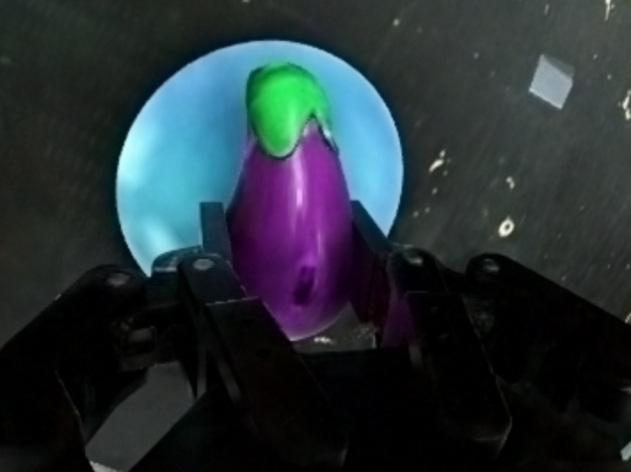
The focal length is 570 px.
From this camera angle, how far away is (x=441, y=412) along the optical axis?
0.080 meters

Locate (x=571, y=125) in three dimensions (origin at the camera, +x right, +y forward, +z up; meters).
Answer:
(0.109, 0.221, 0.042)

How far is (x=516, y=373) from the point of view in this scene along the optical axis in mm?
132

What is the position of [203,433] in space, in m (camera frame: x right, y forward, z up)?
(-0.015, 0.081, -0.030)

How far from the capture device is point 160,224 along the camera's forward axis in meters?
0.184

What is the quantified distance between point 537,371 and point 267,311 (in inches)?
2.57

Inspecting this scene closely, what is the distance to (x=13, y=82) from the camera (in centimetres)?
16.4

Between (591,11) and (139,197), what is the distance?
0.625 ft

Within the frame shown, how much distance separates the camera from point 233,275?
0.389 ft

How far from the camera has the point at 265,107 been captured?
0.142 metres

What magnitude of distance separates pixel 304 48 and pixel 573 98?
0.396 ft

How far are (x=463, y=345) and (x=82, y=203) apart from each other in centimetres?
14.3

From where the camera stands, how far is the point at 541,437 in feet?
0.277

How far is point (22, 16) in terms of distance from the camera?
156mm

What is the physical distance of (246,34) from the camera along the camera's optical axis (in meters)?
0.176

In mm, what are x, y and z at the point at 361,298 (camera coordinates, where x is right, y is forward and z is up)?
(12, 149, -16)

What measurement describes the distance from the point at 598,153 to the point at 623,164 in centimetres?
1.8
